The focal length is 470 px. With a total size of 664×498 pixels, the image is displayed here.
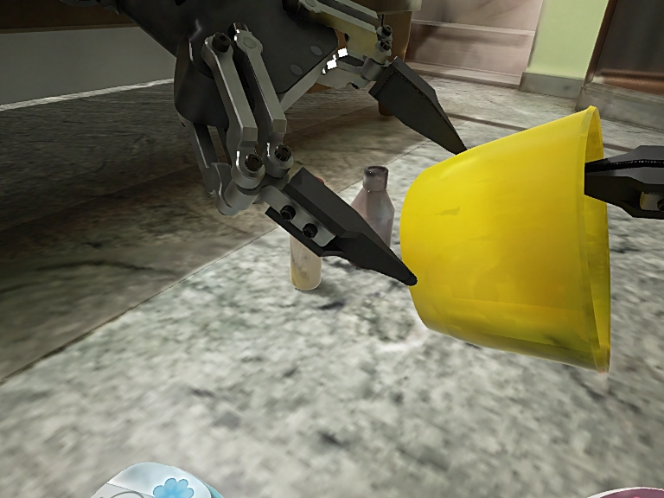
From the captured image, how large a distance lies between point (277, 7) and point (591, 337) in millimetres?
178

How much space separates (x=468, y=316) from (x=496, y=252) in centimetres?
3.2

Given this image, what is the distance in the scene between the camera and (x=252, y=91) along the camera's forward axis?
0.16 meters

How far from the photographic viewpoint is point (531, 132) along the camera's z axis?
0.619 ft

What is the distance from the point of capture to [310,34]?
20.3 cm

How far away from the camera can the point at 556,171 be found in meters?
0.16

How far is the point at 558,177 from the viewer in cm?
15.9

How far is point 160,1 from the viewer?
0.17m

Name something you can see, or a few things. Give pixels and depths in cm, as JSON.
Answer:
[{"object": "yellow container", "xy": [494, 261], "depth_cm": 17.1}]

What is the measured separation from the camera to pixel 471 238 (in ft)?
0.57

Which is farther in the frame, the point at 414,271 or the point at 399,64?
the point at 399,64

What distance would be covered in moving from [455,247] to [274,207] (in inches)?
2.78

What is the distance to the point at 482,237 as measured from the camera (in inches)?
6.79

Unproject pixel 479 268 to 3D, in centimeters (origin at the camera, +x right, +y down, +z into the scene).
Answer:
(5.5, 0.7, 17.5)

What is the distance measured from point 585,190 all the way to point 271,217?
150 mm

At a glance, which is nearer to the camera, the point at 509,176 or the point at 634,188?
the point at 509,176

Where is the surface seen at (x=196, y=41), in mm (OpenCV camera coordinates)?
(-48, -73, 165)

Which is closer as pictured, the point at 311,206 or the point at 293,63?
the point at 311,206
